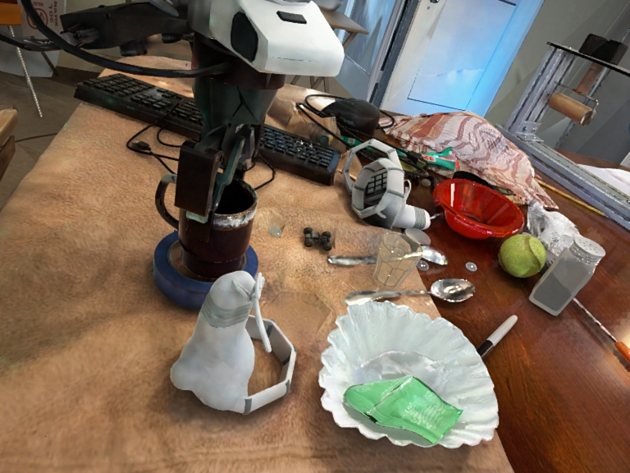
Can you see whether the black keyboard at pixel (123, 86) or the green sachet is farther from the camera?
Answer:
black keyboard
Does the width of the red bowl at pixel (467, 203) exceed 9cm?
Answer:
Yes
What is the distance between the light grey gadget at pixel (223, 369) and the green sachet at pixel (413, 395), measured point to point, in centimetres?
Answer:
17.4
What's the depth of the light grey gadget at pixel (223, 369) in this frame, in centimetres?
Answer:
34.0
